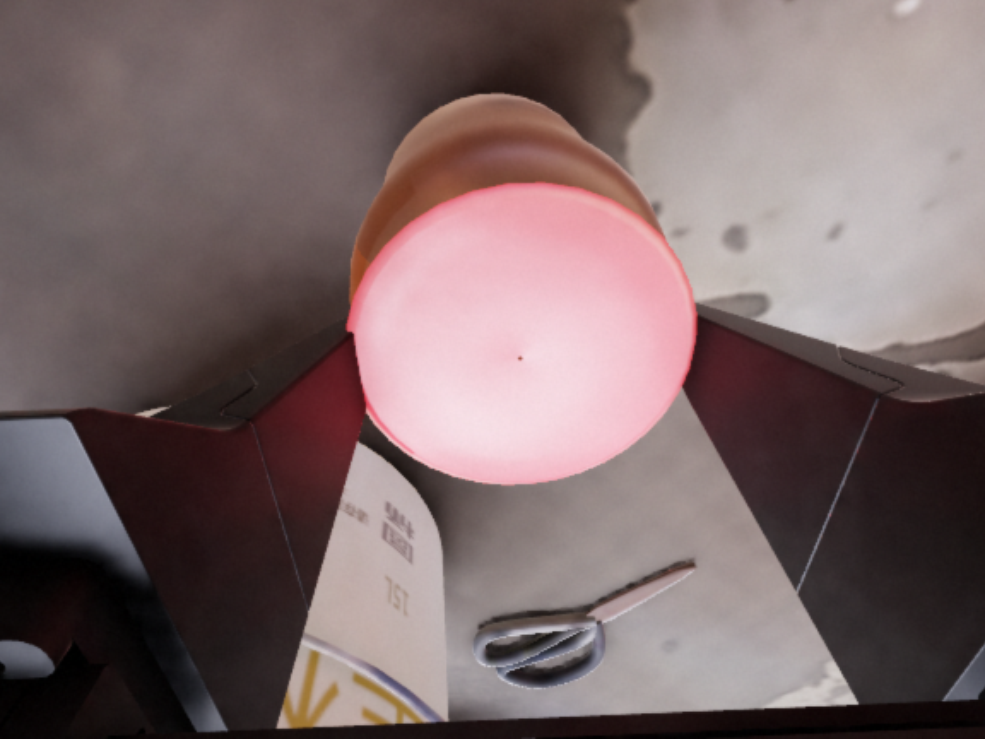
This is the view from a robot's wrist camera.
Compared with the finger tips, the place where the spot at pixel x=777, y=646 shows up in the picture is lower.
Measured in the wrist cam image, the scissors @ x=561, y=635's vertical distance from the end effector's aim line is 30.8 cm down.
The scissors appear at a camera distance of 35.4 cm.
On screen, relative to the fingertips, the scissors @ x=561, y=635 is lower.
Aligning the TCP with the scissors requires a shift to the right.
